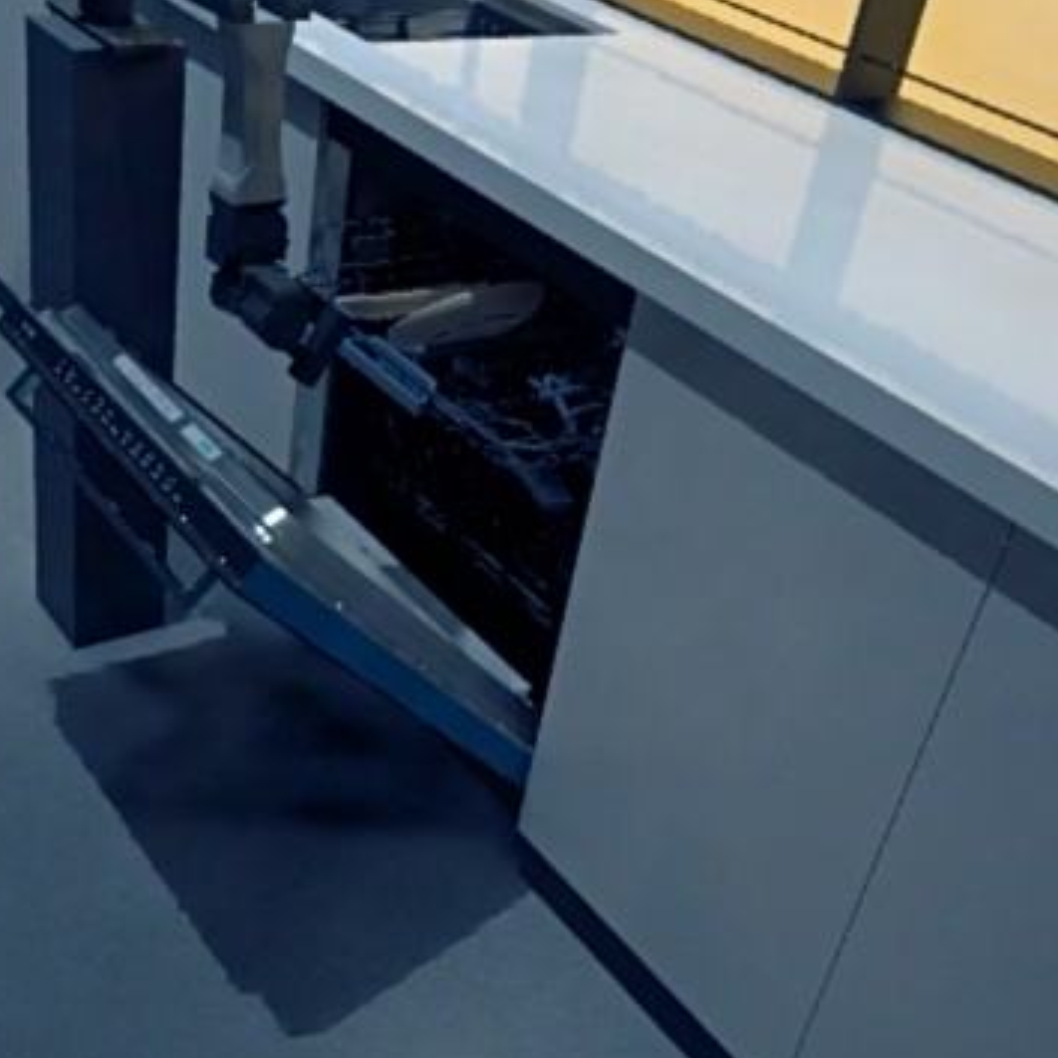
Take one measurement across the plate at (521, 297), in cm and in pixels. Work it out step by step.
Physical size ≈ 18.1 cm
Edges: (388, 331), (540, 301)
Apparent size = √((540 − 388)² + (331 − 301)²) = 155 px
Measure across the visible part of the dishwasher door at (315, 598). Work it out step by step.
Physical size ≈ 74.1 cm
Edges: (21, 372), (531, 764)
Apparent size = √((531 − 21)² + (764 − 372)²) = 643 px
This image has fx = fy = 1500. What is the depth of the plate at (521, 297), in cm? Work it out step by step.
Depth = focal length × physical size / apparent size = 1500 × 18.1 / 155 = 175.2 cm
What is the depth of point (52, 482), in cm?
205.2
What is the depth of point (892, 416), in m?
1.20
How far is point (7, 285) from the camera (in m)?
2.89
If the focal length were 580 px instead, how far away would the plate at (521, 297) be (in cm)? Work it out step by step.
Depth = focal length × physical size / apparent size = 580 × 18.1 / 155 = 67.7 cm
